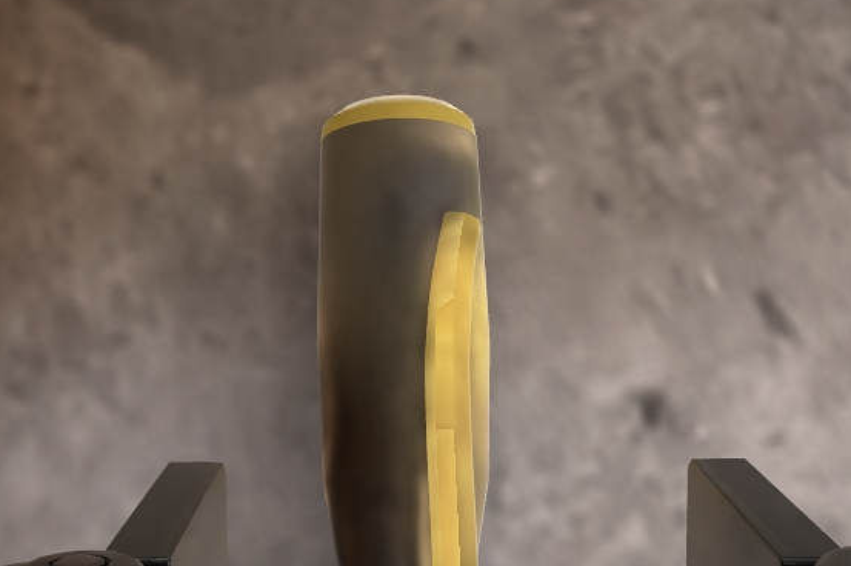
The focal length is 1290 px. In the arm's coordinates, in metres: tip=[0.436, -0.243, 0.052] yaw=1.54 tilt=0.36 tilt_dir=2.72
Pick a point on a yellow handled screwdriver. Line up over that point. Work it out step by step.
Yellow handled screwdriver: at (433, 332)
Spot straight below the gripper: (394, 550)
Offset right in the picture ≈ 0.006 m
Offset up in the picture ≈ 0.035 m
Picture right, in the arm's axes = (cos(yaw), sin(yaw)) = (cos(1.54), sin(1.54)) = (0.031, 1.000)
Picture up, in the arm's axes = (-sin(yaw), cos(yaw)) = (-1.000, 0.031)
Move = offset right * picture right + offset up * picture up = 0.006 * (0.031, 1.000) + 0.035 * (-1.000, 0.031) = (-0.035, 0.007) m
New position = tip + move = (0.436, -0.243) + (-0.035, 0.007) = (0.401, -0.236) m
Length of the move = sqrt((-0.035)^2 + 0.007^2) = 0.036 m
Lined up already (within 0.02 m)? 0.036 >= 0.02, so no
